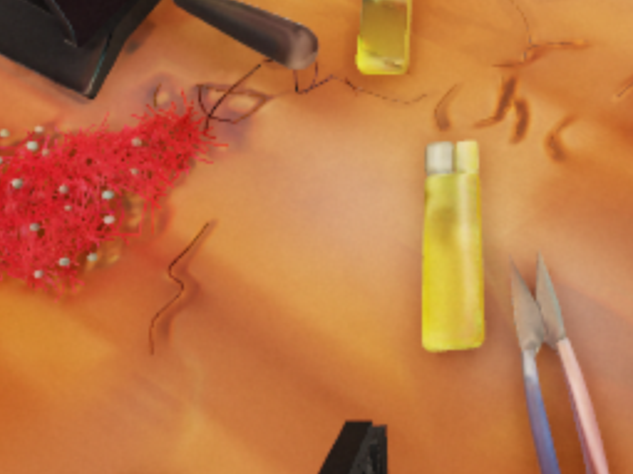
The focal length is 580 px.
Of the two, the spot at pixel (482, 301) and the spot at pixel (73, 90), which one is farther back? spot at pixel (73, 90)
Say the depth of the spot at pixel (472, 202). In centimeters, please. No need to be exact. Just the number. 21
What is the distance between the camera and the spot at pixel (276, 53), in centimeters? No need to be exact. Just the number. 21
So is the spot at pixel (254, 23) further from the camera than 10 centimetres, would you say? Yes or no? Yes
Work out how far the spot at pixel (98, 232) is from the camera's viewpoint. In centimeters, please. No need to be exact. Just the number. 26
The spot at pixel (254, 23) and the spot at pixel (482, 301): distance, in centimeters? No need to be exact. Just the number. 13
